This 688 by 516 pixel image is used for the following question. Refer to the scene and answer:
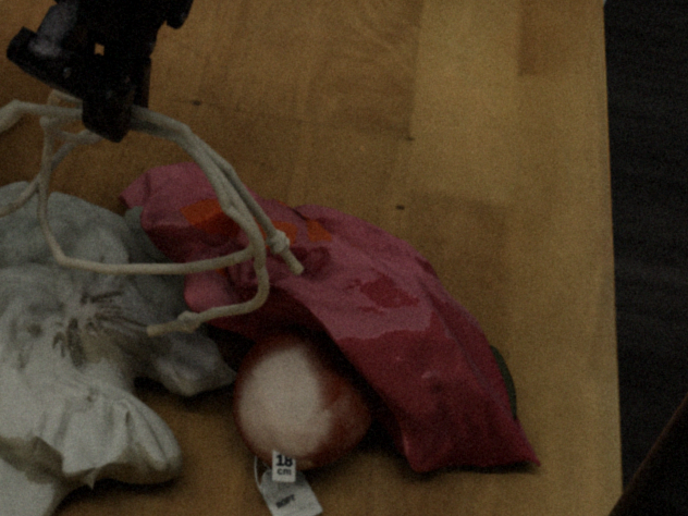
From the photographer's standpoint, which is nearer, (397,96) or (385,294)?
(385,294)

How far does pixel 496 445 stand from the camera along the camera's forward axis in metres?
0.760

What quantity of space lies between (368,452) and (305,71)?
31.6 centimetres

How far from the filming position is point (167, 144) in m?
0.906

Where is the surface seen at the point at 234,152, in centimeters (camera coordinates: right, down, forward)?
(-7.4, -7.1, 90.9)

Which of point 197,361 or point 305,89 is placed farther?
point 305,89

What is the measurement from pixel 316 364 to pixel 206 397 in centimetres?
9.2

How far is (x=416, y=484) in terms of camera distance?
0.769 metres

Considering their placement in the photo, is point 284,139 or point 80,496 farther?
point 284,139

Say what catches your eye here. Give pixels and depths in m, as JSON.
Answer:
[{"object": "radish plush toy", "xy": [321, 418], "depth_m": 0.720}, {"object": "thin white rope", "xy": [49, 122], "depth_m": 0.662}]

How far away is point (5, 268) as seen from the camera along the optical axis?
0.768 m

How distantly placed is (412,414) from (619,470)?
0.149 metres

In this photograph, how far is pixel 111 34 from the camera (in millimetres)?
563

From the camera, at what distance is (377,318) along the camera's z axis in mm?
709

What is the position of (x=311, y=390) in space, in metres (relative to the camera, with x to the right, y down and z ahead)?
(-0.017, 0.071, 0.720)

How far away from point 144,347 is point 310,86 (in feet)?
0.923

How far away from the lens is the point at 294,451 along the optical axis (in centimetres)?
72.2

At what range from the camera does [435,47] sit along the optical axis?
100.4cm
